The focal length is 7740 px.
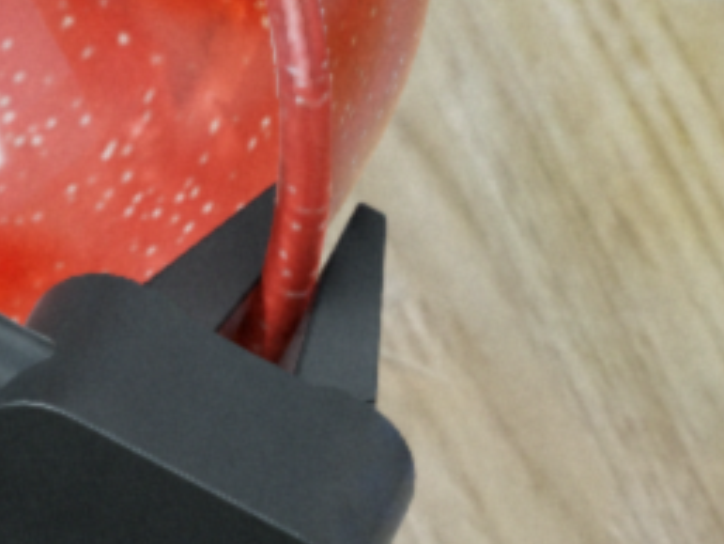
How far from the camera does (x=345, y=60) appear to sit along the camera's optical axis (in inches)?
37.32

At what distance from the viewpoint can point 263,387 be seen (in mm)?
859

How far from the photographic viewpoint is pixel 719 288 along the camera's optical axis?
135.2 cm

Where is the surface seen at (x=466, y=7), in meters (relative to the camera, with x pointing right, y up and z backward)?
(0.018, 0.047, -1.368)

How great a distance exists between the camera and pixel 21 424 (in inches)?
33.13

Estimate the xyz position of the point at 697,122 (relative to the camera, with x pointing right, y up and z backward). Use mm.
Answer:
(59, 26, -1363)

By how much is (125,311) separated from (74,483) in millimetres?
25

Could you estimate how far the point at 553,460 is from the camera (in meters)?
1.34

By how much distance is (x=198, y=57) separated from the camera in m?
1.03

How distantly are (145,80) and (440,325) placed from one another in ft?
1.02

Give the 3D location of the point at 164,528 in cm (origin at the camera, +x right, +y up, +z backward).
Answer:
(-2.1, -2.8, -84.3)

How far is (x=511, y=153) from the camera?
135.9 centimetres

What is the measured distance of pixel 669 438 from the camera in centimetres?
134.1

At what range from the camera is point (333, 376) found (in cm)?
94.7
